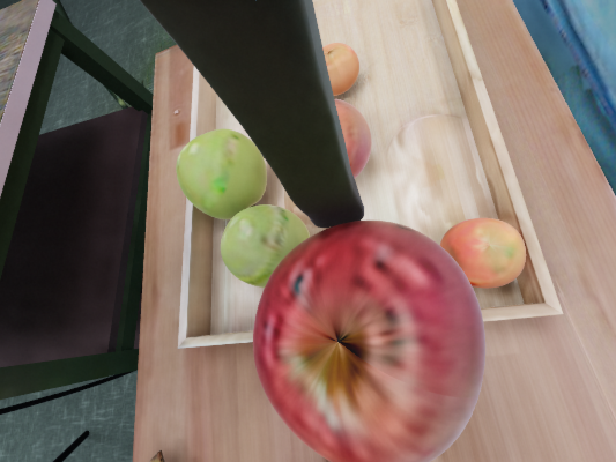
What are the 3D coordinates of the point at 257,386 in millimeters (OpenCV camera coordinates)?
(-44, 139, 254)

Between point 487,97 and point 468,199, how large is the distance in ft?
0.27

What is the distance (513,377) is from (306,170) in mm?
228

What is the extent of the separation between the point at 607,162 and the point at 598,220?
0.36 m

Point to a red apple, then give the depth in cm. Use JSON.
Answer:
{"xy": [334, 364], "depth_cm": 7.3}

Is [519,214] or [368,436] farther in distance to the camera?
[519,214]

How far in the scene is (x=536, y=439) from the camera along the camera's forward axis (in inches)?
7.12

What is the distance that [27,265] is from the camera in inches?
20.28

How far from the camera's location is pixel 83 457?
0.85 metres

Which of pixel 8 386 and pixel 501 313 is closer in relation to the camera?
pixel 501 313

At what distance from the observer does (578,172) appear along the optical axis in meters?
0.21

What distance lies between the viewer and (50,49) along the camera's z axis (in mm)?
392

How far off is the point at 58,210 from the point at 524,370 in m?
0.70

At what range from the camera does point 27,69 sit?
0.35 metres

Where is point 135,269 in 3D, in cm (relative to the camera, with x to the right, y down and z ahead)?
(-27.5, 6.2, 46.8)

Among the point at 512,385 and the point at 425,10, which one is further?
the point at 425,10

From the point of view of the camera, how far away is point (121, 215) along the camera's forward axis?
1.582 feet

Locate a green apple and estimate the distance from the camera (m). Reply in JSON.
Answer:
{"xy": [221, 168], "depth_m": 0.238}

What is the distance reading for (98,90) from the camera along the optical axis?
1.34 m
